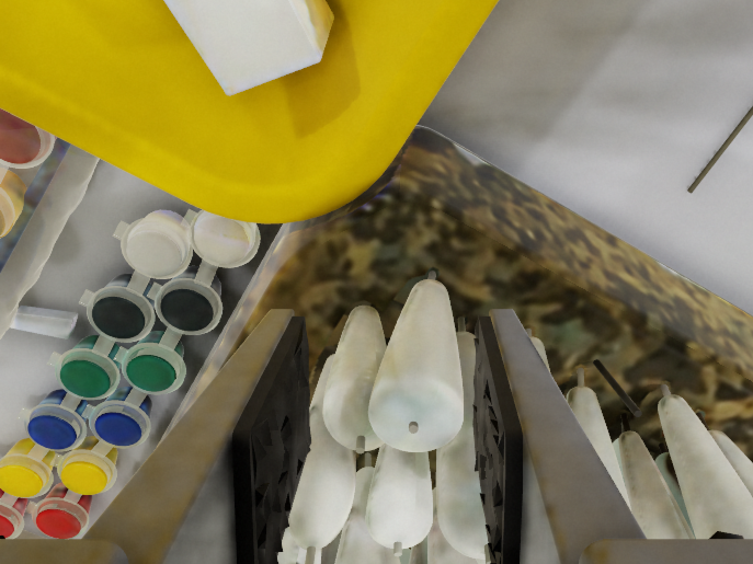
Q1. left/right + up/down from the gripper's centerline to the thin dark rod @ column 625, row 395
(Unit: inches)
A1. 2.0 inches right, 0.8 inches down

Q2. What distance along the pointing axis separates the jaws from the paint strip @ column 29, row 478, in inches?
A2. Approx. 4.9 inches

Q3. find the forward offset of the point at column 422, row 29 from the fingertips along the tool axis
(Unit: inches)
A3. Approx. 2.0 inches

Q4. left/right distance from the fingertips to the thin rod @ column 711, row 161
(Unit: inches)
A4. 3.5 inches right

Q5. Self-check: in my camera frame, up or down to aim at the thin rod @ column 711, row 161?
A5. Up

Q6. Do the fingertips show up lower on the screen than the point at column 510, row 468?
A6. No

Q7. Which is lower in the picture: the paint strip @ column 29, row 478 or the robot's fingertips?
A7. The paint strip @ column 29, row 478

